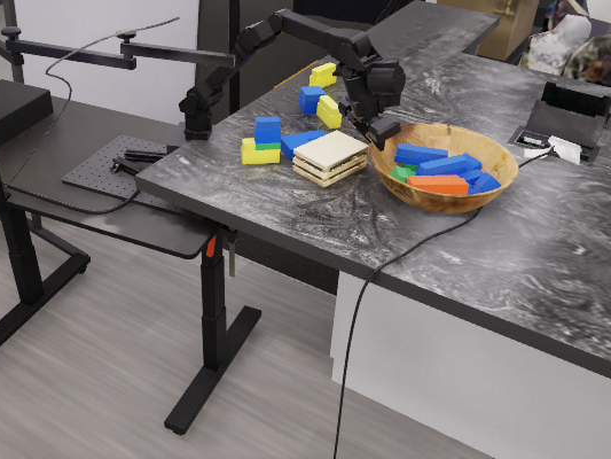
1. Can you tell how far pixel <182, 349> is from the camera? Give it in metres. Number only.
2.47
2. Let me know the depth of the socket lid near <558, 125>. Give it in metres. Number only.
1.90
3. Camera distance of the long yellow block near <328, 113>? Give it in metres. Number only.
1.86
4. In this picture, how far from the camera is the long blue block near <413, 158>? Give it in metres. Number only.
1.64
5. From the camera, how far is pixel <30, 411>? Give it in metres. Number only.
2.19
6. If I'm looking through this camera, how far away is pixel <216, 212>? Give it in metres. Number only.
1.52
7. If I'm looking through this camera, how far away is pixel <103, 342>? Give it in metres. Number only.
2.47
